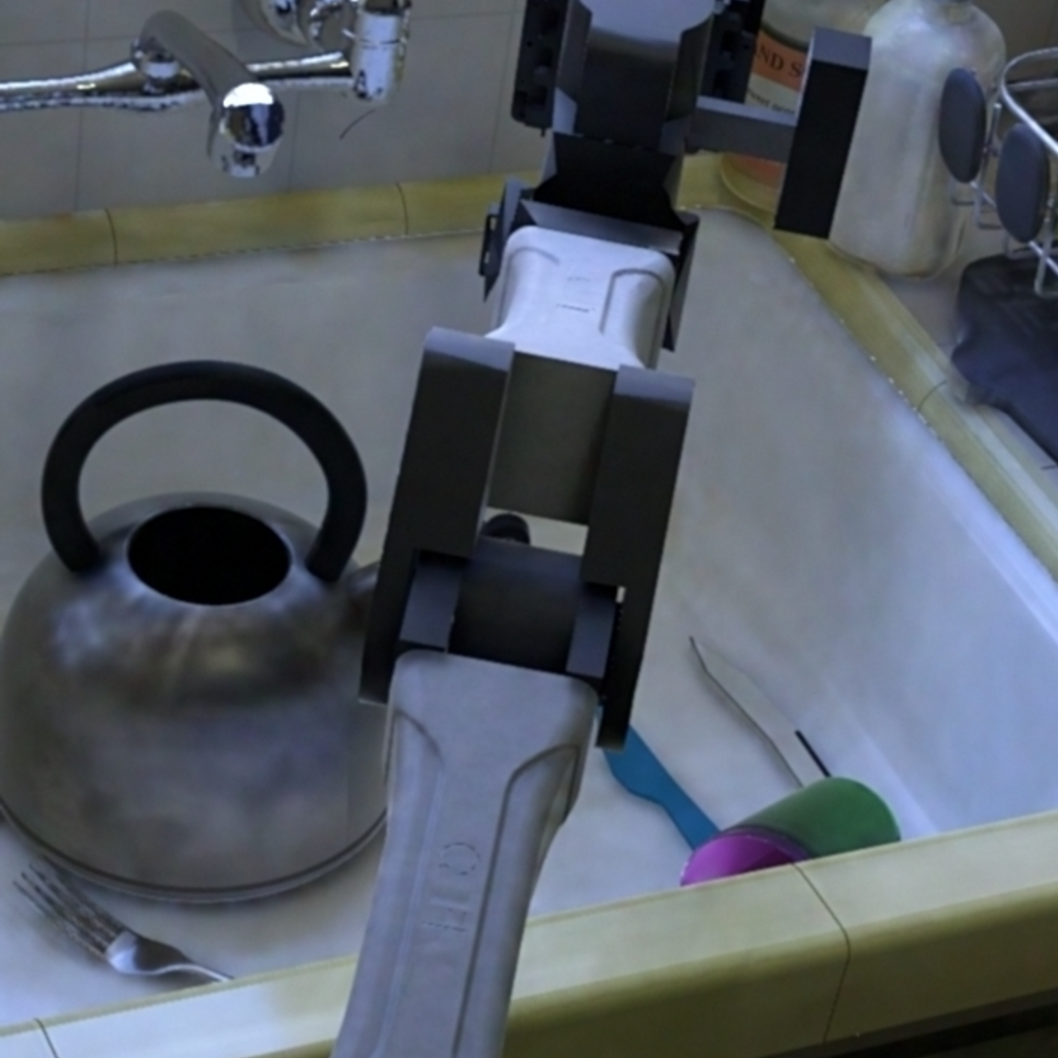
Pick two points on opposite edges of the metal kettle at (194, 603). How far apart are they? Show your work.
Real span ≈ 24.8 cm
Edge pixels: (194, 360), (194, 902)
Apparent span = 902 - 360 = 542 px
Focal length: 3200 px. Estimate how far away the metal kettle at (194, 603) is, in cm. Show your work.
Distance = focal length · real span / apparent span = 3200 · 24.8 / 542 = 146.4 cm
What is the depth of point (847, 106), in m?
1.352
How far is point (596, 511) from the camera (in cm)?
104.0
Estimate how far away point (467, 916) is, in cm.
95.9
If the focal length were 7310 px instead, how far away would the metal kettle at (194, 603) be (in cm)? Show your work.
Distance = focal length · real span / apparent span = 7310 · 24.8 / 542 = 334.5 cm
